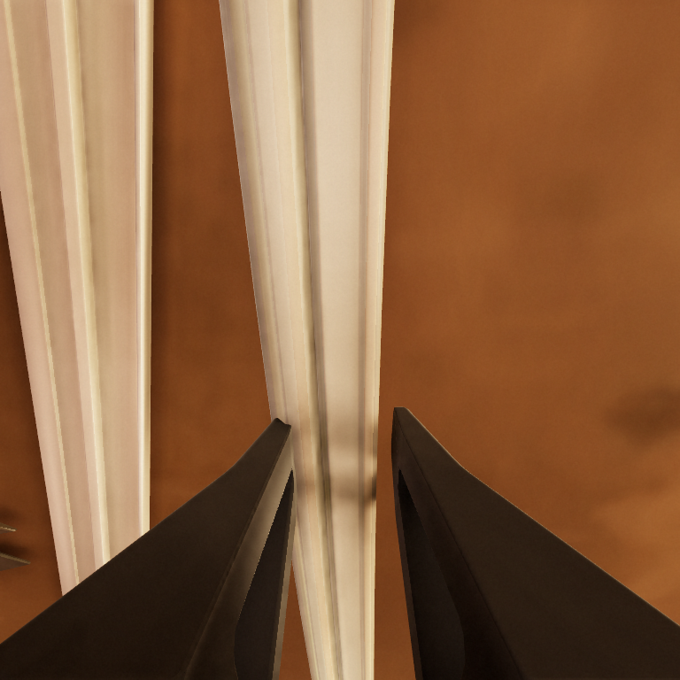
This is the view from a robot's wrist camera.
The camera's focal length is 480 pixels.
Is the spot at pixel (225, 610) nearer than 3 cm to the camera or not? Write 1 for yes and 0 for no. 0
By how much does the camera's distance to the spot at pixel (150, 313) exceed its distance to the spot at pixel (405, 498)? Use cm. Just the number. 5.8
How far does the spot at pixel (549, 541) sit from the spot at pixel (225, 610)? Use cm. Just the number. 4.0
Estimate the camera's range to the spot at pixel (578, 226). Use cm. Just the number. 14.9
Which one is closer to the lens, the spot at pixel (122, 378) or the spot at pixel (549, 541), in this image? spot at pixel (549, 541)
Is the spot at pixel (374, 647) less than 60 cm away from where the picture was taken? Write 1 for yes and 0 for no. 1
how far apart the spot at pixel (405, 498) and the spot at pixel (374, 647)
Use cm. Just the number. 22.7
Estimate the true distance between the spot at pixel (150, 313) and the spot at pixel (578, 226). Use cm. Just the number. 14.1
